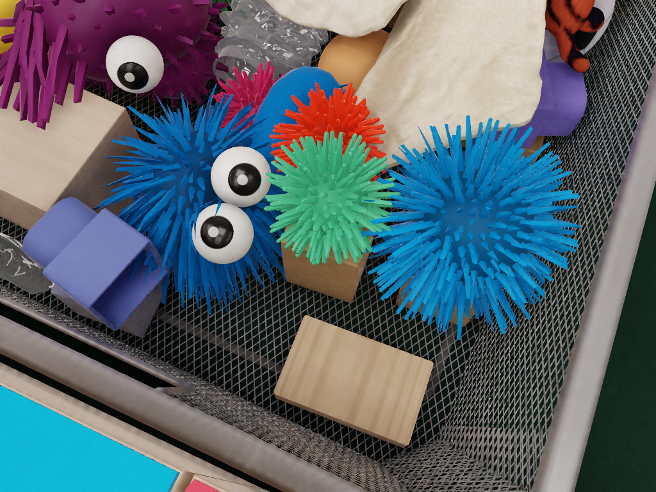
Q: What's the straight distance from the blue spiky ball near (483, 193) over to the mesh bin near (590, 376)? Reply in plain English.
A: They're about 6.0 cm apart.
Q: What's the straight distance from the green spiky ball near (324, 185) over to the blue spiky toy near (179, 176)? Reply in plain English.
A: They're about 5.5 cm apart.
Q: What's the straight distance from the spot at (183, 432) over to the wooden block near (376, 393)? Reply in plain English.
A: They're about 8.9 cm apart.
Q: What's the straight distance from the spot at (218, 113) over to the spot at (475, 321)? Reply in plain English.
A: They're about 13.5 cm apart.
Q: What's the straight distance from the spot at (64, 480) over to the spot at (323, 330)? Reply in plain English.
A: They're about 15.4 cm apart.
